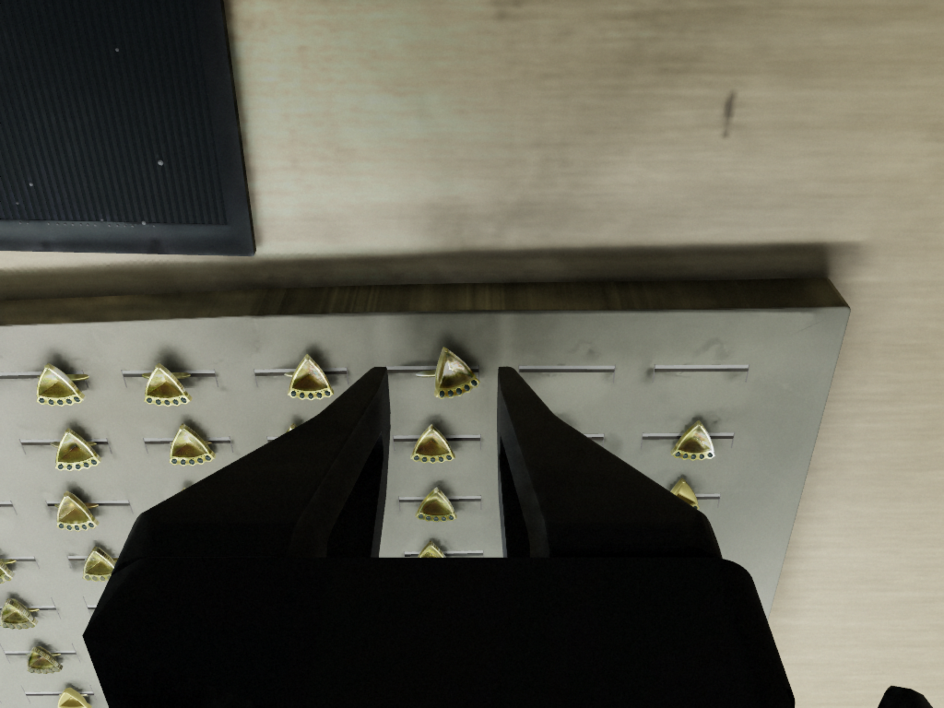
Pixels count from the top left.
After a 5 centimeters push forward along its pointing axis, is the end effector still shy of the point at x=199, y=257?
No.
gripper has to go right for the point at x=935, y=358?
Yes.
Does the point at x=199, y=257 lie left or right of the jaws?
Left.
